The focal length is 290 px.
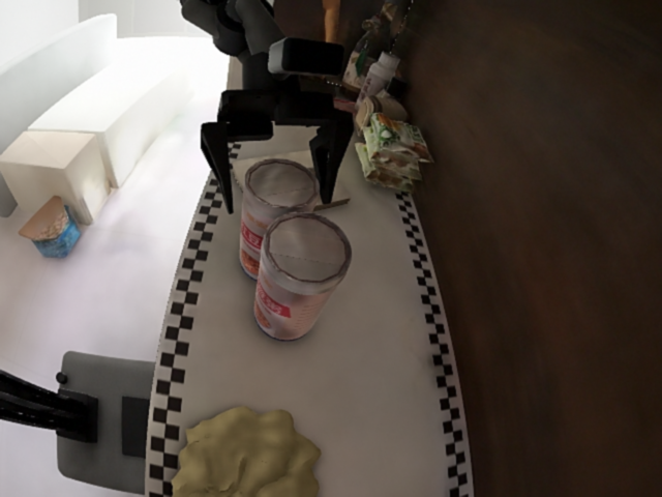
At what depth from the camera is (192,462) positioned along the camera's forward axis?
171 mm

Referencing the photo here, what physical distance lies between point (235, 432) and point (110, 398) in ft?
2.754

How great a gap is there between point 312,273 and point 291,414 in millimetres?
144

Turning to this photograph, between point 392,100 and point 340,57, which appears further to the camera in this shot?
point 392,100

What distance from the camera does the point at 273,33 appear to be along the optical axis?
0.672ft

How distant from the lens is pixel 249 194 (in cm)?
21.6

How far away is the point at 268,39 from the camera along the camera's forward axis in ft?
0.675

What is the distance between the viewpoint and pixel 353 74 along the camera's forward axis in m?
0.612

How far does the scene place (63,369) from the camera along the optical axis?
0.620 m

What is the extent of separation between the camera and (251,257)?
273 mm

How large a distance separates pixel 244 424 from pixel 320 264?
15.7 cm

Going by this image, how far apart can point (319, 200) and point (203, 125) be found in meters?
0.215

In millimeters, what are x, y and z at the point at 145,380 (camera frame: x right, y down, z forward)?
(-603, 429, 726)

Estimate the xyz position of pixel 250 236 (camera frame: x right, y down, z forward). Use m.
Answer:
(-0.072, -0.011, 0.251)

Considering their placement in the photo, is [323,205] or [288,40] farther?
[323,205]

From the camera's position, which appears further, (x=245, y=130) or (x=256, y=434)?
(x=245, y=130)

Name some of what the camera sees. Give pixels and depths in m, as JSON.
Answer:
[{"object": "blue bag", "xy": [56, 229], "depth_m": 0.863}, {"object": "pale pink can", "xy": [271, 303], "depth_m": 0.218}, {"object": "green snack packet", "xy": [393, 129], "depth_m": 0.411}]

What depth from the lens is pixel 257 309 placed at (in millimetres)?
255
